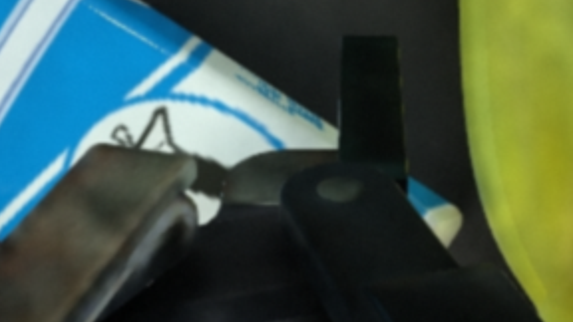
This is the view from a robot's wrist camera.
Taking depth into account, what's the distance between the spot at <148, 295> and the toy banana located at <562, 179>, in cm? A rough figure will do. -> 9 centimetres.
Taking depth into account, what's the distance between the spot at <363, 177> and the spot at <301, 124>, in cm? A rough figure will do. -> 7 centimetres.
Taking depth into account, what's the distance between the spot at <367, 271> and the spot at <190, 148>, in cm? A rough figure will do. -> 8 centimetres.
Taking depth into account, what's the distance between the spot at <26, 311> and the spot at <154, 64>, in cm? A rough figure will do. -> 10 centimetres.
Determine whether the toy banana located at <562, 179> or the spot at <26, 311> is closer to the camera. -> The spot at <26, 311>.
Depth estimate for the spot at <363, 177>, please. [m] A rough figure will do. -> 0.13 metres.
